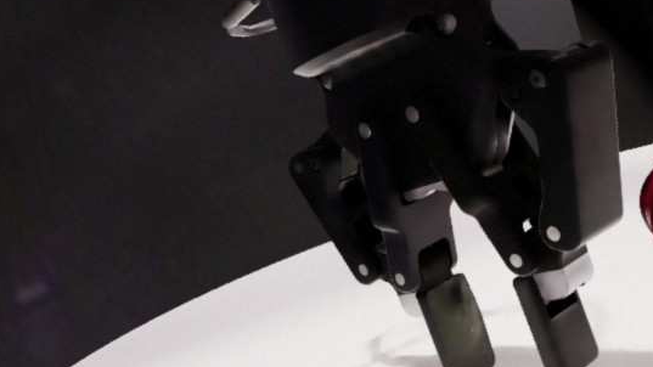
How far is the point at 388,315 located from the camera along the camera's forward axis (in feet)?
2.03

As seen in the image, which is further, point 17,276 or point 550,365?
point 17,276

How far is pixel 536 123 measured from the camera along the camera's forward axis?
27.2 centimetres

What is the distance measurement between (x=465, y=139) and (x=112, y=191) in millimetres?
1190

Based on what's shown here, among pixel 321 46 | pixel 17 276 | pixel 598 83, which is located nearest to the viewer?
pixel 598 83

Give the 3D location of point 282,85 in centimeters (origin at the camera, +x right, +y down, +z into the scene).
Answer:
(-8.7, -19.5, 184.1)

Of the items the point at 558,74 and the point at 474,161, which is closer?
the point at 558,74

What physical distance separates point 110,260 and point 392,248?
1.12 meters

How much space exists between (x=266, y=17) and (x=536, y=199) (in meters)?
1.59

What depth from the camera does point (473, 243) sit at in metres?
0.77

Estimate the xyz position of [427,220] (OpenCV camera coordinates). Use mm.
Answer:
(37, 14, 338)

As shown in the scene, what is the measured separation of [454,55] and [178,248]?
1268 mm

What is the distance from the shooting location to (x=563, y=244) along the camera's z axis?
279 mm

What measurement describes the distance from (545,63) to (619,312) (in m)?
0.26

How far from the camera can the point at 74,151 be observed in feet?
4.54

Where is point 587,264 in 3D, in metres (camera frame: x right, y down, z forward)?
(0.084, 0.026, 0.297)

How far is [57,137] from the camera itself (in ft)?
4.47

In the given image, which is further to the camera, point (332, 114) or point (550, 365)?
point (332, 114)

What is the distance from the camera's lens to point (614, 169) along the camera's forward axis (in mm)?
284

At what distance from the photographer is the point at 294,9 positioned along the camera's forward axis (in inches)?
11.76

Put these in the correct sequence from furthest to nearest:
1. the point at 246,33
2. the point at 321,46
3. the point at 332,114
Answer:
the point at 246,33 > the point at 332,114 > the point at 321,46

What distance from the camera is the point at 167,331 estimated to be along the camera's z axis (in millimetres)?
783

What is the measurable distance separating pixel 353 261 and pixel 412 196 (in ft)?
0.14
